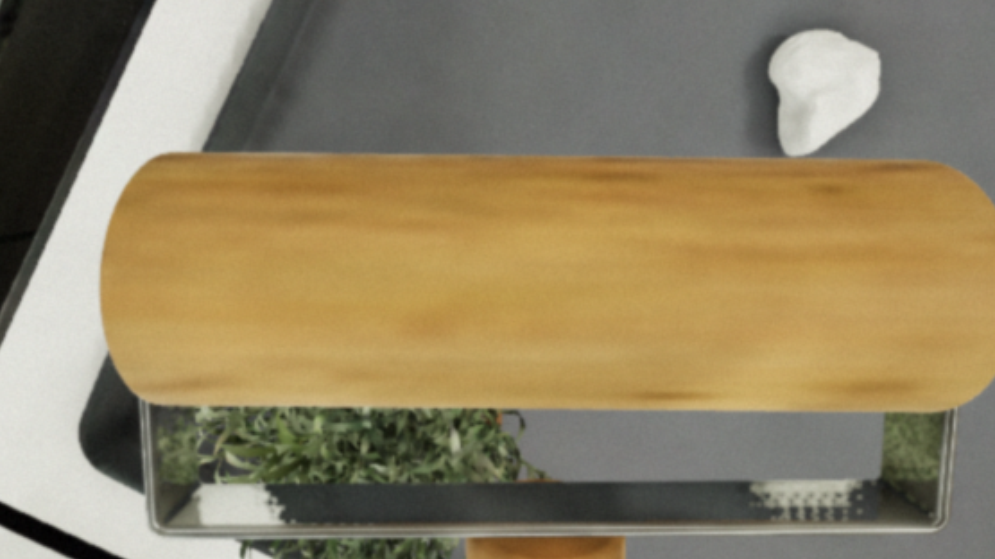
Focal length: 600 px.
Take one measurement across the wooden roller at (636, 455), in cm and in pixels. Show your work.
Real size ≈ 12.8 cm
Opposite edges: (141, 451), (955, 459)
Size in the image = √((955 - 141)² + (459 - 451)²) = 814 px
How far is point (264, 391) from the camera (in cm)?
8.2
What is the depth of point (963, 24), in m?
0.32
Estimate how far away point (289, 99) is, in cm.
31.6
